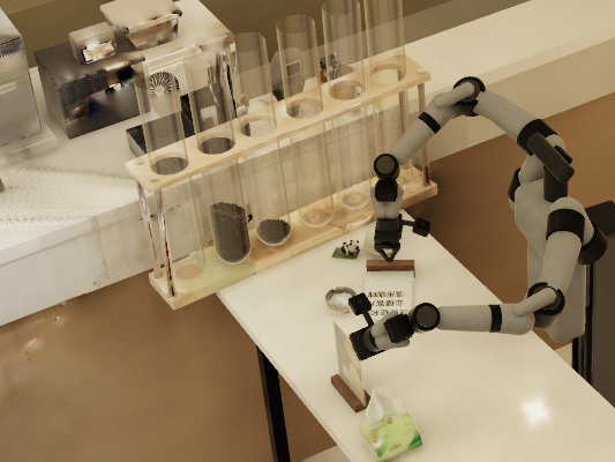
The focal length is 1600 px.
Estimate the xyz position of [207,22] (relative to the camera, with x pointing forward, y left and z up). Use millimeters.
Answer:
(4847, 304, 630)

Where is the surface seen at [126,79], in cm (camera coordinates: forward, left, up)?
(454.9, 51.4, 43.0)

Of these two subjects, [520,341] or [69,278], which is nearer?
[520,341]

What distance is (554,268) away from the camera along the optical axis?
365.1cm

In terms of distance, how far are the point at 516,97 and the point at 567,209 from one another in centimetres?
107.7

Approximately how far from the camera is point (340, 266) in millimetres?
4364

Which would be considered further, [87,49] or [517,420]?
[87,49]

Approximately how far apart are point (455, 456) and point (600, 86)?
159.4 cm

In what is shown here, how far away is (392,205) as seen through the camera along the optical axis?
4.110m

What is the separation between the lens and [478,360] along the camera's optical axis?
13.152 feet

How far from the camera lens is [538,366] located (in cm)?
397.1

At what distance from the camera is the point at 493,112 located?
404.6 centimetres

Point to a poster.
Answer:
[347, 369]

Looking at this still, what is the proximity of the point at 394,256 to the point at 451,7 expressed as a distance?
1.547m

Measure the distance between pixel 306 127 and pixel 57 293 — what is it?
2.679 ft

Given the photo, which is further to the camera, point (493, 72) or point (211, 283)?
point (493, 72)

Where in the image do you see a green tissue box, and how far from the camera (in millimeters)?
(390, 429), 3743 millimeters

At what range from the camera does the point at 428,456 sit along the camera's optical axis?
148.05 inches

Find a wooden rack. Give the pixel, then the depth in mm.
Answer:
[248,135], 4183 mm

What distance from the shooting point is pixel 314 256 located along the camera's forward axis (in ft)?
14.459
